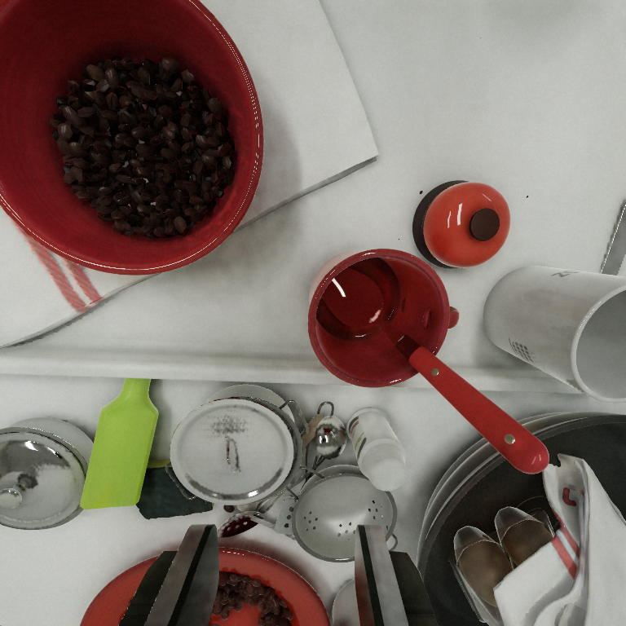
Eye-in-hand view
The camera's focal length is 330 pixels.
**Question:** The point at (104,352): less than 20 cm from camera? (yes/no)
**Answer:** no

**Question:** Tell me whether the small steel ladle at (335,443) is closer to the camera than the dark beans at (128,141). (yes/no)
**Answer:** no

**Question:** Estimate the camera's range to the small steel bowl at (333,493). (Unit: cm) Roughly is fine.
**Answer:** It's 33 cm away.

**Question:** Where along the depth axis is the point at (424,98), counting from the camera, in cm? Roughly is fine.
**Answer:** It's about 25 cm away.

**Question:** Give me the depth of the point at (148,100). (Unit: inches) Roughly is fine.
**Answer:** 9 in.

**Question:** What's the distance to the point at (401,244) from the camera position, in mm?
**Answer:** Roughly 275 mm.

